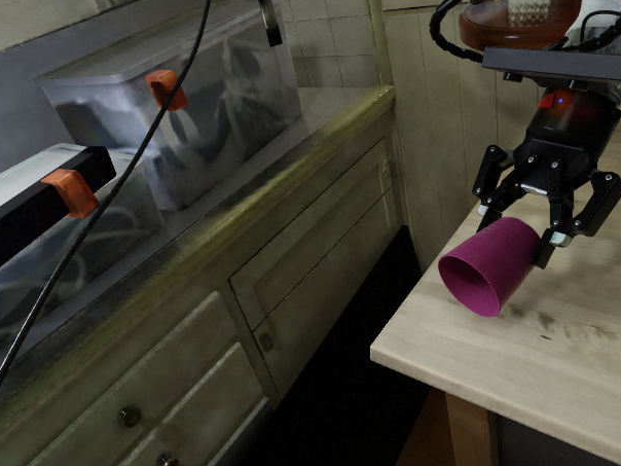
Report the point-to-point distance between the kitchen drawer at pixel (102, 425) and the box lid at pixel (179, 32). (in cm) 69.5 cm
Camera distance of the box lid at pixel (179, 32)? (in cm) 92.3 cm
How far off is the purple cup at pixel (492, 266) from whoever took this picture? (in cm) 44.6 cm
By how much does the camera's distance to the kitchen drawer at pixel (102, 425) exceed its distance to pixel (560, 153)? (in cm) 24.1 cm
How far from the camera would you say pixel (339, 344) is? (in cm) 111.0 cm
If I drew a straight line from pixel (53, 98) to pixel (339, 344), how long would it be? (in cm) 76.0 cm
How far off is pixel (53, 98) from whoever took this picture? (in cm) 87.7 cm
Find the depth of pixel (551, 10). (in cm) 78.0 cm
